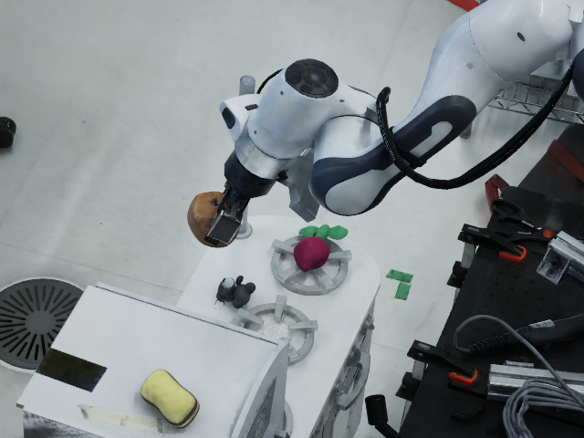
Depth-wise, of the scissors near 529,236 and the yellow plush near 178,398, the nearer is the yellow plush.
Of the spot at 534,22 and the plush beet near 315,254, the one in front from the camera's view is the spot at 534,22.
The vector from the scissors near 529,236 to the yellow plush near 178,398 has a length of 0.74 meters.
The spot at 395,160 is at a depth of 2.74 meters.
The camera depth at the spot at 462,354 is 3.21 meters.
Looking through the camera, the spot at 267,388 is about 2.99 meters away.
